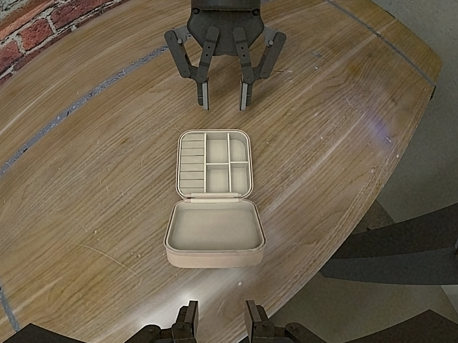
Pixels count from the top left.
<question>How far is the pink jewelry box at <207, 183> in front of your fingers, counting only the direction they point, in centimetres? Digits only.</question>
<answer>15.2</answer>
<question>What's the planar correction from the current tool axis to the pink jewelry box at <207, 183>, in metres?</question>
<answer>0.016 left and 0.106 up</answer>
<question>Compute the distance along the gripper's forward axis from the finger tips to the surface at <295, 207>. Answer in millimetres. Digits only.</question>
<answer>144</answer>
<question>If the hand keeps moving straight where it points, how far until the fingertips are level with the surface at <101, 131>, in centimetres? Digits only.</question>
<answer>18.1</answer>
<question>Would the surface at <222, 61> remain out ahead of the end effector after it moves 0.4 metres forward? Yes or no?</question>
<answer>no</answer>
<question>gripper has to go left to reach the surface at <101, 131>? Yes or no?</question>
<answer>yes</answer>
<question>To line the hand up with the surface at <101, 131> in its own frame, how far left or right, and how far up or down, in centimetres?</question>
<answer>19.4 left and 18.8 up</answer>
